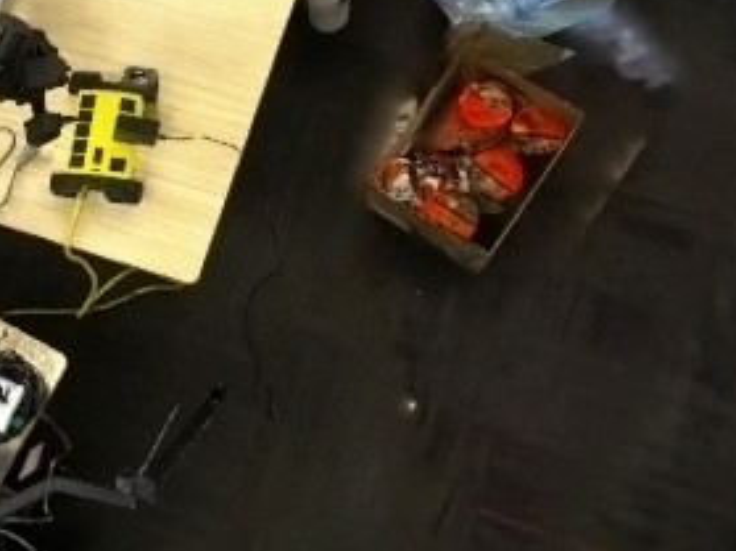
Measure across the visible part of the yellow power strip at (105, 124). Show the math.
Real size ≈ 20.3 cm
Edge pixels: (96, 192), (112, 82)
Size in the image = √((112 - 96)² + (192 - 82)²) = 111 px
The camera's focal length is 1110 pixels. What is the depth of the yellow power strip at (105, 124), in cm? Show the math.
Depth = focal length · real size / size in the image = 1110 · 20.3 / 111 = 203.0 cm
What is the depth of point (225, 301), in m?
2.76
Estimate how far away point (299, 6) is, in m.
3.01
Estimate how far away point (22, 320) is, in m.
2.79
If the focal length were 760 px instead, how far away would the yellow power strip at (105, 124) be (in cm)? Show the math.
Depth = focal length · real size / size in the image = 760 · 20.3 / 111 = 139.0 cm
